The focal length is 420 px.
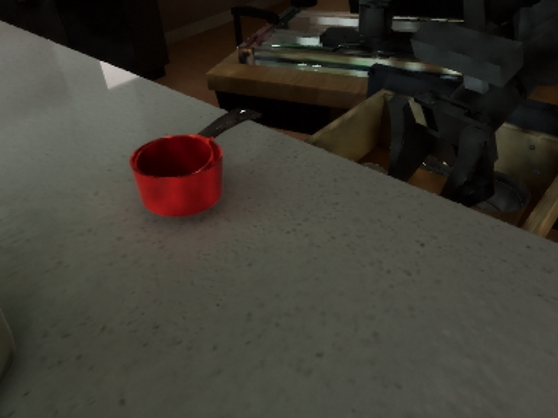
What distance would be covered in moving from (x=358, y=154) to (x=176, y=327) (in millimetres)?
463

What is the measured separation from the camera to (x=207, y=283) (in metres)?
0.278

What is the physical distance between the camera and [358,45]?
76.9 centimetres

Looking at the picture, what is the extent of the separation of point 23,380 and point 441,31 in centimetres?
41.5

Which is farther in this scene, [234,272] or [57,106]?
[57,106]

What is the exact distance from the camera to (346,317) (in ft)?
0.839

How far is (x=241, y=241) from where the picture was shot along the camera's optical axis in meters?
0.308

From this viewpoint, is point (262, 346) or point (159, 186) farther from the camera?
point (159, 186)

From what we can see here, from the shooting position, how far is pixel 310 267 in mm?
286

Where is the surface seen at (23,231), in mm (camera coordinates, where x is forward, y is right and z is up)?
(325, -204, -18)

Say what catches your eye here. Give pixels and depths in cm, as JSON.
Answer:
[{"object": "large red measuring cup", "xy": [209, 190], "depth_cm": 32.2}]

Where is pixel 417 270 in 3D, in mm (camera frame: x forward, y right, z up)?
(282, 90, -40)

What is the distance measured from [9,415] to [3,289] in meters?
0.098

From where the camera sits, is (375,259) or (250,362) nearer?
(250,362)

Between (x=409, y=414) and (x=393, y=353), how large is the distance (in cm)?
3.3

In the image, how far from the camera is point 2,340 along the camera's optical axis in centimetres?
22.0

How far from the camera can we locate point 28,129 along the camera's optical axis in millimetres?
457

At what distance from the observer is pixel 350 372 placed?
9.01 inches
